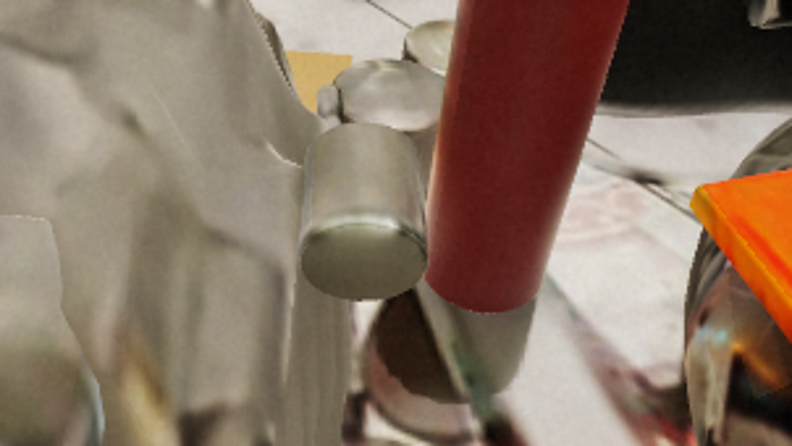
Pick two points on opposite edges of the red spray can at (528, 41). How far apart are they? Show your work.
Actual span ≈ 5.3 cm
Edge pixels: (453, 30), (613, 54)
Span in pixels = √((613 - 453)² + (54 - 30)²) = 162 px
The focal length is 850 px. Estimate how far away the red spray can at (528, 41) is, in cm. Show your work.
Depth = focal length × actual span / span in pixels = 850 × 5.3 / 162 = 27.8 cm
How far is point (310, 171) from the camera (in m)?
0.254
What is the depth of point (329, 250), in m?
0.238
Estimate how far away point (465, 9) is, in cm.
28.0
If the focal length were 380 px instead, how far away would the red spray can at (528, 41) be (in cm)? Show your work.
Depth = focal length × actual span / span in pixels = 380 × 5.3 / 162 = 12.4 cm
